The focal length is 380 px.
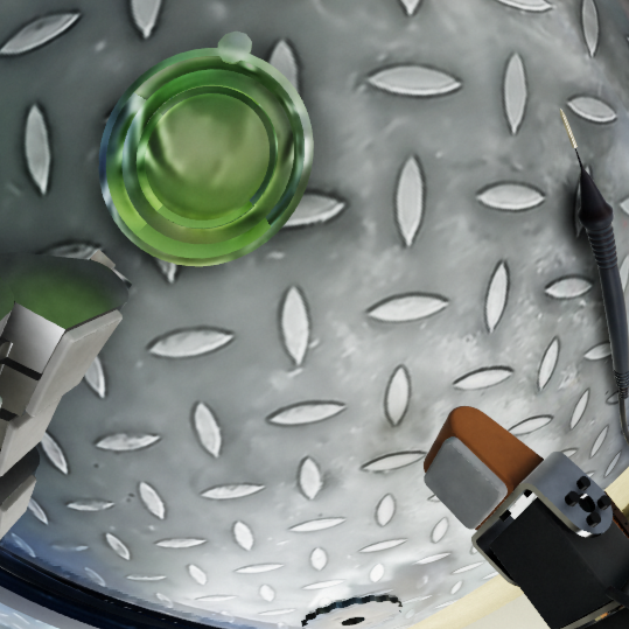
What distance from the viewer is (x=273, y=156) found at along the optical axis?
3.39 inches

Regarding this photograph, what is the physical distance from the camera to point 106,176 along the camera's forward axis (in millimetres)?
77

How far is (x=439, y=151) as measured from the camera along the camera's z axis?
0.313ft

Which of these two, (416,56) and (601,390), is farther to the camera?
(601,390)

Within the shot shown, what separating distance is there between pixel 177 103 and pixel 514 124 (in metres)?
0.092

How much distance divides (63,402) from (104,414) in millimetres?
16

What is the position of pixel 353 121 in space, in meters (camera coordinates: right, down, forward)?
(0.009, -0.050, 0.090)

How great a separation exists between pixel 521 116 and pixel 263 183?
78 millimetres

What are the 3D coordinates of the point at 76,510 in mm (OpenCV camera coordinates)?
(-110, 85, 133)

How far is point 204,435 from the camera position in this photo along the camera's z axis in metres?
0.124

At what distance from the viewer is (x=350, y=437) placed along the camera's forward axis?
0.438 ft

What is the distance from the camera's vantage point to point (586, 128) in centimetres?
9.5

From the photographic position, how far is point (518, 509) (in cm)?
18.1

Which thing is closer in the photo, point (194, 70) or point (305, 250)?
point (194, 70)

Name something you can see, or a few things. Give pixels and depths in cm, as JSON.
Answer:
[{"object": "black multimeter probe", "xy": [599, 216], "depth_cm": 9.5}, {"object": "metal sprocket", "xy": [330, 624], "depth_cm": 20.5}, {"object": "green glass cup", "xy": [196, 168], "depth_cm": 8.6}]

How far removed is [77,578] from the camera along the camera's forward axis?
158 millimetres

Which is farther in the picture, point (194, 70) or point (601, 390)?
point (601, 390)

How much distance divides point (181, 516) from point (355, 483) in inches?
3.03
